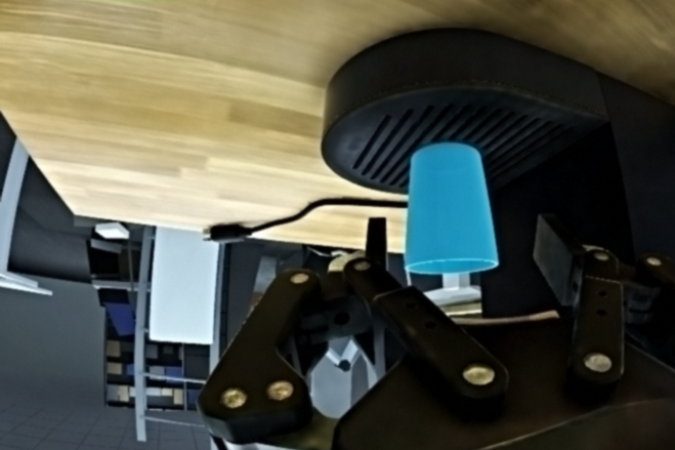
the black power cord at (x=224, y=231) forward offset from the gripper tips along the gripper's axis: 220 mm
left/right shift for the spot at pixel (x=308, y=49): Left: 64 mm
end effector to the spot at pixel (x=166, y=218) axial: 212 mm
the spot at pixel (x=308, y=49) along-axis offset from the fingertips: 15 mm
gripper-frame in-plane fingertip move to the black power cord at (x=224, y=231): Left: 208 mm, down: 102 mm
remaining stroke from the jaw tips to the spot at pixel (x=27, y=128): 40 mm
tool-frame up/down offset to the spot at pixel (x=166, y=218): Down: 84 mm
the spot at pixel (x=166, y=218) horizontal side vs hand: Left
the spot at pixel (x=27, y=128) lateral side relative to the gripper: Left
